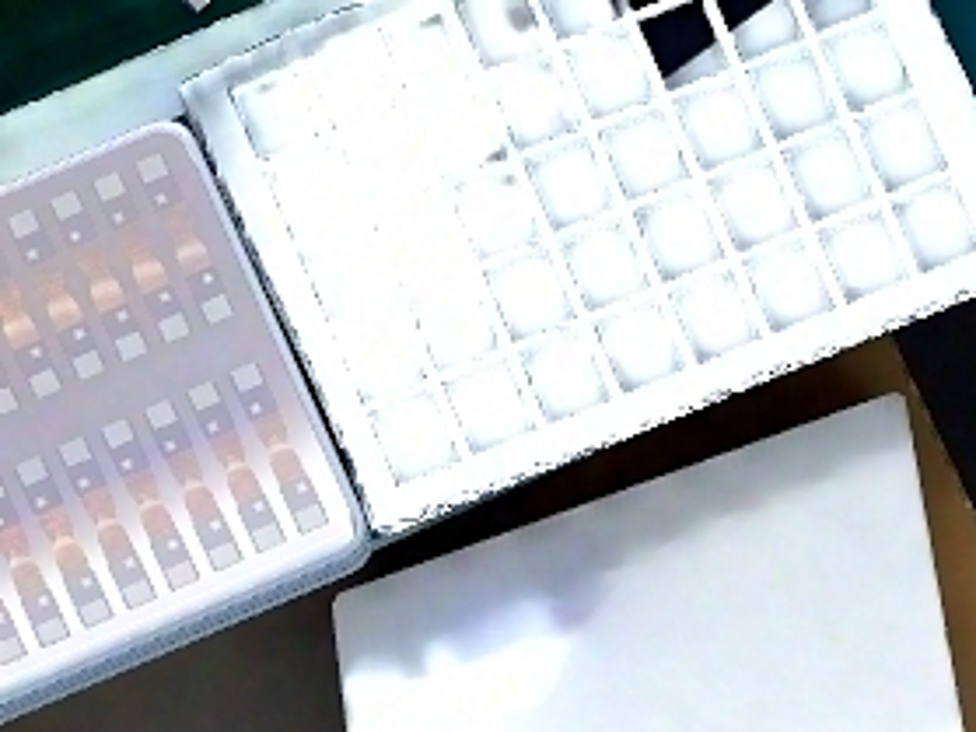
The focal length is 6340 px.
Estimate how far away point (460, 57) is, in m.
4.285
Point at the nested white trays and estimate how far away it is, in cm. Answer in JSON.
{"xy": [498, 337], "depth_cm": 424.5}
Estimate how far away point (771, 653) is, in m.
4.434
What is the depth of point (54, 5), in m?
4.331
